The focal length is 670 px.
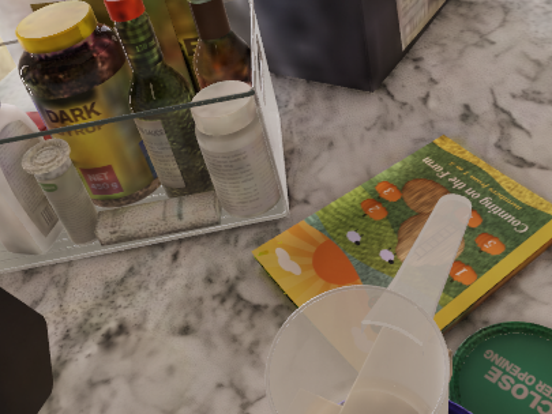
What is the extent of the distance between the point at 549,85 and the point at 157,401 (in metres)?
0.421

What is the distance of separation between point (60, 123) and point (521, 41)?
437mm

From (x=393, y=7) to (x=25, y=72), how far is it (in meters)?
0.326

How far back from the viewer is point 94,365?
1.543 ft

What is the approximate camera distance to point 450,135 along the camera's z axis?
562mm

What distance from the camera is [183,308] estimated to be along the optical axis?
0.489 metres

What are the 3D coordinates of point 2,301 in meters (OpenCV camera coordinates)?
(-0.033, 0.011, 0.085)

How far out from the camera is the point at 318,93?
0.646m

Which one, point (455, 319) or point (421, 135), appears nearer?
point (455, 319)

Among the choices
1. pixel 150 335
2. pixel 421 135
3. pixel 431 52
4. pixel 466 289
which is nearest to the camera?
pixel 466 289

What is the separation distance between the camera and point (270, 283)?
48.8 centimetres

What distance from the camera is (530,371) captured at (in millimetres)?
392

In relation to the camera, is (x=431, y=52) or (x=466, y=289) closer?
(x=466, y=289)

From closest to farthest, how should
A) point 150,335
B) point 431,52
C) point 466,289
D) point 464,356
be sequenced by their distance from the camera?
point 464,356 → point 466,289 → point 150,335 → point 431,52

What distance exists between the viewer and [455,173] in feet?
1.673

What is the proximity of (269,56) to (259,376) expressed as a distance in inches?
13.75

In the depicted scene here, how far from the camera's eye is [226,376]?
44.1 cm

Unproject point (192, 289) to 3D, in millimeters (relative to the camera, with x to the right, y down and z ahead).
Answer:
(-59, 59, 500)

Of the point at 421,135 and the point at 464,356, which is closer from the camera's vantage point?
the point at 464,356

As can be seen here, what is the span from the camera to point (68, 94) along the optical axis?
491mm

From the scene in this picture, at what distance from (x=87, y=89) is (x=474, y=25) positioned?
1.334ft

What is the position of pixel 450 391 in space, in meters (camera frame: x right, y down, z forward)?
(0.101, 0.106, 0.390)

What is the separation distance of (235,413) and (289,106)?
1.025 ft
